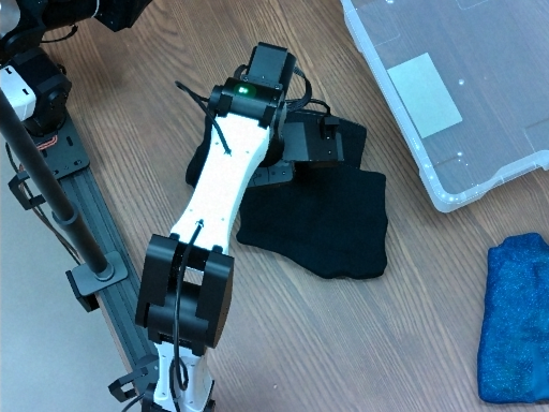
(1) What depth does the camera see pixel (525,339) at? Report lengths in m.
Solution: approximately 1.70 m
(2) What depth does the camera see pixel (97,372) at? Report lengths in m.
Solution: approximately 2.49 m
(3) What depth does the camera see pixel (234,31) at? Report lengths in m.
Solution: approximately 1.87 m
